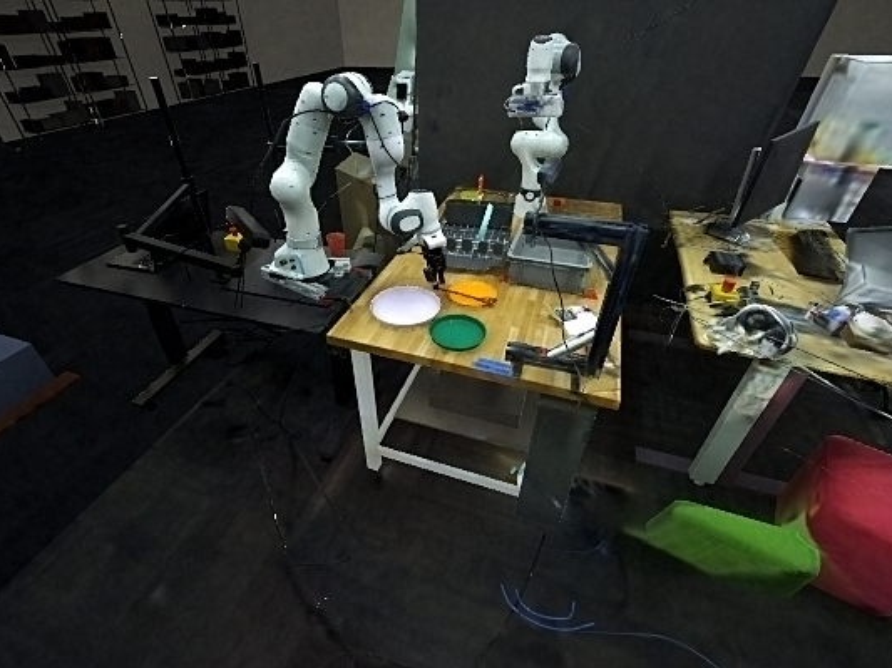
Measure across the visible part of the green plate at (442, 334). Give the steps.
True span ≈ 18.8 cm
Opposite edges: (428, 333), (486, 333)
Apparent span = 486 − 428 = 58 px
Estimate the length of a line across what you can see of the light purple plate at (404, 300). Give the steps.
True span ≈ 24.8 cm
Opposite edges: (369, 307), (439, 307)
Apparent span = 439 − 369 = 70 px
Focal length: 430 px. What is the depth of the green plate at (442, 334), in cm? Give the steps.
Distance = focal length × true span / apparent span = 430 × 18.8 / 58 = 139.4 cm
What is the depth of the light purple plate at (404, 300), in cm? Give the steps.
Distance = focal length × true span / apparent span = 430 × 24.8 / 70 = 152.3 cm
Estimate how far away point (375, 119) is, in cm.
122.8
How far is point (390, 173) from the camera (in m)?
1.401
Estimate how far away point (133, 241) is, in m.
1.010
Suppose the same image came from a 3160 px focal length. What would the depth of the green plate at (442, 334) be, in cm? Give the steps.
Distance = focal length × true span / apparent span = 3160 × 18.8 / 58 = 1024.3 cm
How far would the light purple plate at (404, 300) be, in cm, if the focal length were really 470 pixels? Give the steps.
Distance = focal length × true span / apparent span = 470 × 24.8 / 70 = 166.5 cm
